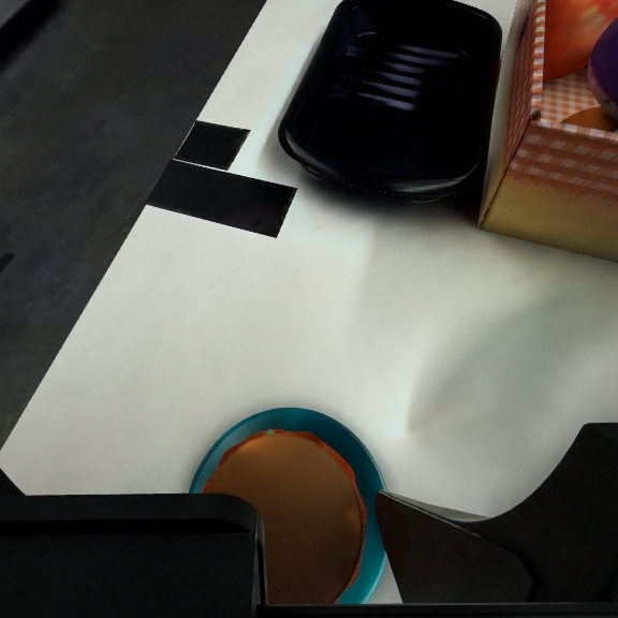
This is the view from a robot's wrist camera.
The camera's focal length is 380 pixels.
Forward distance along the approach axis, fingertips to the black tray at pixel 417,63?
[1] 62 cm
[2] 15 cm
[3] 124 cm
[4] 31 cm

[4] 31 cm

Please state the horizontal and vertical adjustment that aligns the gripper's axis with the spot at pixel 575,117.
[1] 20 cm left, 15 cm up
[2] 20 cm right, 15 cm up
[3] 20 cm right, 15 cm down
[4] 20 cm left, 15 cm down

[2] 20 cm right, 15 cm up

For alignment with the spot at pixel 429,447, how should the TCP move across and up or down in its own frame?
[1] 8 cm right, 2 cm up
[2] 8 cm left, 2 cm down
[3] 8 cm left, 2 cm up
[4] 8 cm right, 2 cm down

[4] 8 cm right, 2 cm down

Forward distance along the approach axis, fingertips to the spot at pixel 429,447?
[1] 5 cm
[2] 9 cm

[1] 5 cm

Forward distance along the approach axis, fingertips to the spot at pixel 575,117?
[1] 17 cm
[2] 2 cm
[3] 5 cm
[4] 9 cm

[1] 17 cm

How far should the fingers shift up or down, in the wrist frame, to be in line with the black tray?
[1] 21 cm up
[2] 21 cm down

[1] 21 cm up

